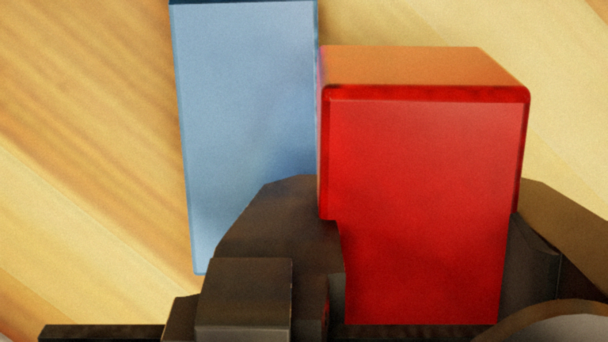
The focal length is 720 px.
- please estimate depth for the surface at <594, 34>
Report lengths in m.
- 0.168 m
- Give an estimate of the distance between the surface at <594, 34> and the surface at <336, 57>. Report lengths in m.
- 0.082 m
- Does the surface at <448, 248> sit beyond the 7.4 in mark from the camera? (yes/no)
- no
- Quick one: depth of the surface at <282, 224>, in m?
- 0.103 m
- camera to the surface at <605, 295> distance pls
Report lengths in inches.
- 3.2 in
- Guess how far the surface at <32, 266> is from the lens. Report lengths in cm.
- 19.0 cm
